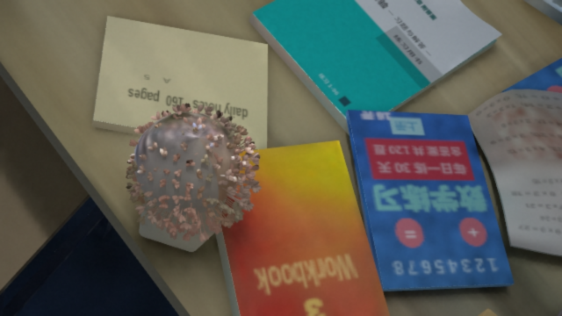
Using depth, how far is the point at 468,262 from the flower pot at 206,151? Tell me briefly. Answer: approx 34.6 cm
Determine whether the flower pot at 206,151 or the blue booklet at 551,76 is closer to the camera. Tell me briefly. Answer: Pretty sure it's the flower pot.
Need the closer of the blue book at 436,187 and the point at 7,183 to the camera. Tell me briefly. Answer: The blue book at 436,187 sits closer.
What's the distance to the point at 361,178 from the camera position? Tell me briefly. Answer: I'd say 97.5 cm.
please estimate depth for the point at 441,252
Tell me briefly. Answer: Maybe 96.0 cm.
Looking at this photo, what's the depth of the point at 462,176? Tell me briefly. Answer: I'd estimate 101.6 cm.
